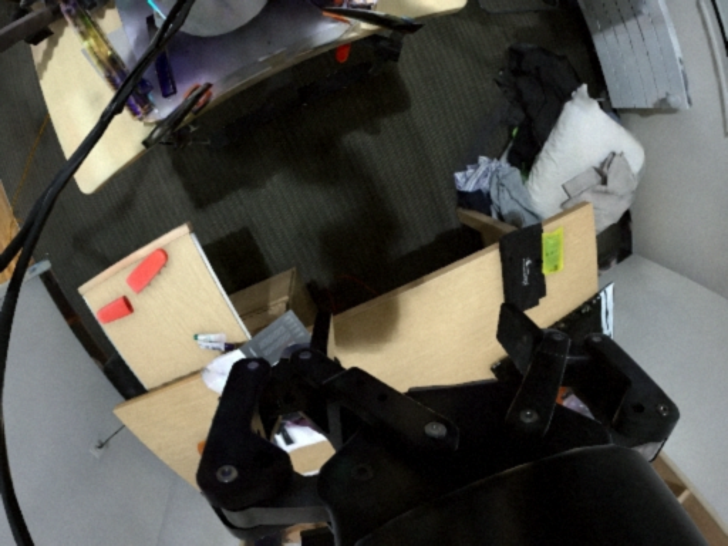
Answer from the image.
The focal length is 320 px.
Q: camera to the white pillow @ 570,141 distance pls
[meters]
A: The depth is 0.941 meters.
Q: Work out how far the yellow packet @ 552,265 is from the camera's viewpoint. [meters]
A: Around 0.594 meters.
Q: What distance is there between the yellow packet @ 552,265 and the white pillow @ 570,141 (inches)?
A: Roughly 26.8 inches.
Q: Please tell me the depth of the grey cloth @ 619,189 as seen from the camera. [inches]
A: Its depth is about 34.4 inches.
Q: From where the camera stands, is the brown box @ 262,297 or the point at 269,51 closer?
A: Pretty sure it's the point at 269,51.
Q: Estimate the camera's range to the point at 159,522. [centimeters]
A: I'd say 104.6 centimeters.
